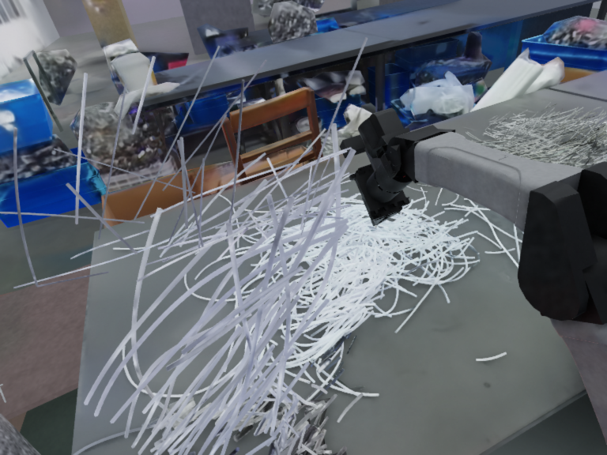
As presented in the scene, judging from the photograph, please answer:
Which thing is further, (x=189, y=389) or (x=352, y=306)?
(x=352, y=306)

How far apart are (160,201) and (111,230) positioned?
4.674 ft

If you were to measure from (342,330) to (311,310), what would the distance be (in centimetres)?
28.2

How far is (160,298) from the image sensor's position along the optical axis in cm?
38.5

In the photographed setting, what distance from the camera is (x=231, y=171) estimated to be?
1656 mm

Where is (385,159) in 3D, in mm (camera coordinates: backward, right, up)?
(-533, 118, 97)

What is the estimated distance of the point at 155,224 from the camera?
0.348m

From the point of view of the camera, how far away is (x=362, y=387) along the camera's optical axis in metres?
0.616

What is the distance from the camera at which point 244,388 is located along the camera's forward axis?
43.2 cm

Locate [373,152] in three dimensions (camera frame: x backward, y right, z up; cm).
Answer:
(-60.0, 11.4, 12.3)

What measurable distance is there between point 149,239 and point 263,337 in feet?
0.536

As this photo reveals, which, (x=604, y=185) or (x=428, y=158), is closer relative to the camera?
(x=604, y=185)

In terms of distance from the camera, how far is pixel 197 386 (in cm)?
44.6

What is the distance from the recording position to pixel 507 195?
372mm

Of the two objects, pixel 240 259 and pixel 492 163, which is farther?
pixel 492 163

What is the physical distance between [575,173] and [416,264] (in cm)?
50.4

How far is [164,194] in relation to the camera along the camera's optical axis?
63.59 inches

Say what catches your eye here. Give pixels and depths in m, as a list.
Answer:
- wooden chair (265,111): 1.237 m
